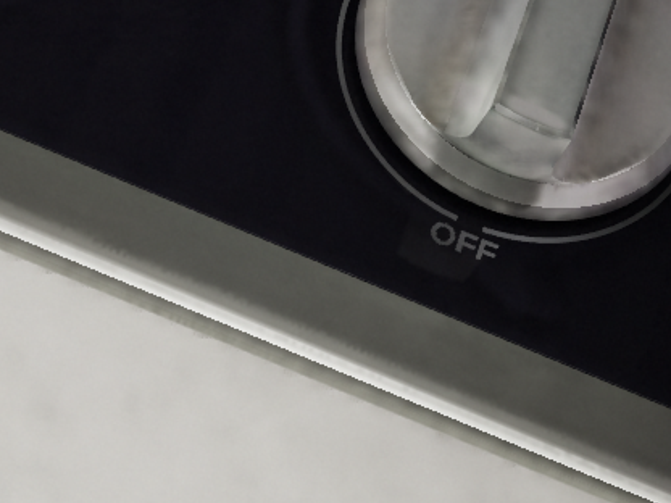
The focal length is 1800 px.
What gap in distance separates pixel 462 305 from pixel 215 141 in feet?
0.11

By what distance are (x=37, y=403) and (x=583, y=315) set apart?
2.40 inches

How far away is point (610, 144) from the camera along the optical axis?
203 mm

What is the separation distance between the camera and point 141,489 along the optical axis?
18.9cm

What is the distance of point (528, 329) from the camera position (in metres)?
0.20

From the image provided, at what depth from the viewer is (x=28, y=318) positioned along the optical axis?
193 mm

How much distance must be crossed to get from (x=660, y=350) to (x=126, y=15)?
0.233ft

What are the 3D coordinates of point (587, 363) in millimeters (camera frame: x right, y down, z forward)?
(28, 12, 200)

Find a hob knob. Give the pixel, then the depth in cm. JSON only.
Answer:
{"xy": [500, 2], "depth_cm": 20.4}

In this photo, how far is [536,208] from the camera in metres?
0.20

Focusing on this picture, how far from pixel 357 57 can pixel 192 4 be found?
20mm

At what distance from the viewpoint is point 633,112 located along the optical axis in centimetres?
20.6

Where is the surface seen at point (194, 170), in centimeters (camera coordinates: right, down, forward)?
(-1.6, -0.9, 19.8)

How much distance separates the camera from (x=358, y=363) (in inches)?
7.65

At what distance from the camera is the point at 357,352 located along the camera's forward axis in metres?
0.20
